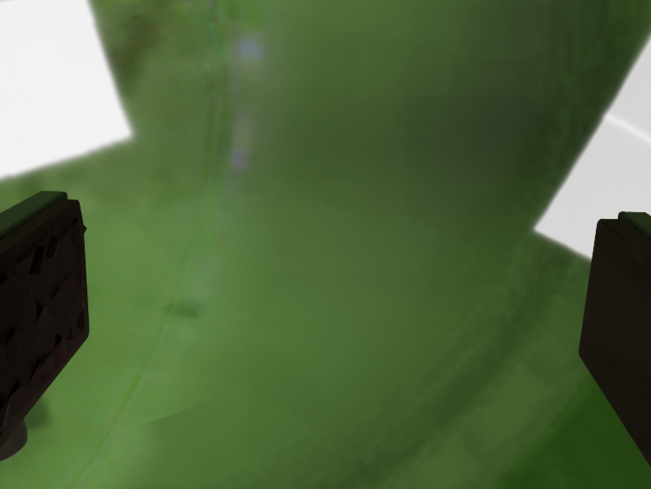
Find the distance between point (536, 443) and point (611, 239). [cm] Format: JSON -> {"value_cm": 11.0}
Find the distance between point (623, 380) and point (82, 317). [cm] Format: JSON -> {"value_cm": 6.7}
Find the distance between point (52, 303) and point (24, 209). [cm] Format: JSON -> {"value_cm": 1.2}
